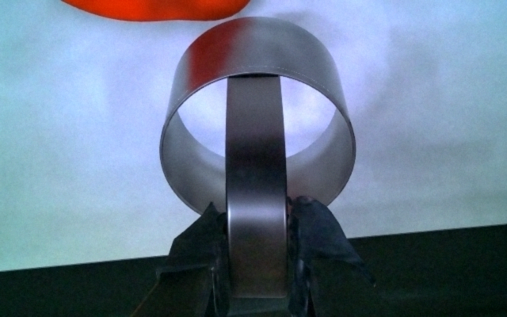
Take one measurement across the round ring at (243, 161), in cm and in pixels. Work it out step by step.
True size ≈ 5.7 cm
Edge pixels: (167, 181), (353, 134)
Apparent size = √((353 − 167)² + (181 − 134)²) = 192 px
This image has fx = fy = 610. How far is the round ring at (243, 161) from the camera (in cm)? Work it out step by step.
Depth = focal length × true size ÷ apparent size = 610 × 5.7 ÷ 192 = 18.1 cm
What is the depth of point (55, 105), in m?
0.254
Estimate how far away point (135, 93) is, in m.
0.251
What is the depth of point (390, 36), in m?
0.237
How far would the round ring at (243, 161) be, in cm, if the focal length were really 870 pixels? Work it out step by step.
Depth = focal length × true size ÷ apparent size = 870 × 5.7 ÷ 192 = 25.8 cm
